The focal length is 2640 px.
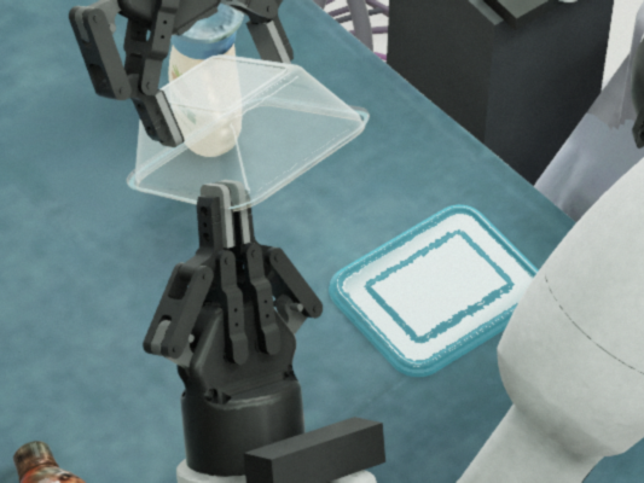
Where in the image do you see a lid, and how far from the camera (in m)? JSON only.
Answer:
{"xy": [462, 303], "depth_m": 2.023}

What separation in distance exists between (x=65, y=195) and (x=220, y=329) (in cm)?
53.0

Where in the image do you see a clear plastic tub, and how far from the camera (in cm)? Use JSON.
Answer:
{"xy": [274, 139], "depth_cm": 159.6}

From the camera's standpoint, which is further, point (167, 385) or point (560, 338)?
point (167, 385)

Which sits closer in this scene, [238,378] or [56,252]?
[238,378]

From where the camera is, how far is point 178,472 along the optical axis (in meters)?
1.623

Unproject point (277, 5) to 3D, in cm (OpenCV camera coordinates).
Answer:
(-2.8, -14.7, 164.3)

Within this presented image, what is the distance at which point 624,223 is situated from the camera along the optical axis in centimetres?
143.9

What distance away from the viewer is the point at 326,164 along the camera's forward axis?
211.7 cm

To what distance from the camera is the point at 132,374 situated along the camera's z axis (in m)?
1.988

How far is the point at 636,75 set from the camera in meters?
1.511

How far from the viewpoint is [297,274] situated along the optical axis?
5.345 ft

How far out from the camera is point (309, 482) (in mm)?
1563

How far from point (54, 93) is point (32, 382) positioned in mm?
289

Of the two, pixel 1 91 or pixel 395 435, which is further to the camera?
pixel 1 91

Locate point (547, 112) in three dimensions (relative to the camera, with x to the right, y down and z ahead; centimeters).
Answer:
(20.3, -11.6, 237.3)

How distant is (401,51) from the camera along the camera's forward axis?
2383mm

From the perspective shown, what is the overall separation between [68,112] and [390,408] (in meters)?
0.388

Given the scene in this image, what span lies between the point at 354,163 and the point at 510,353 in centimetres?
64.5
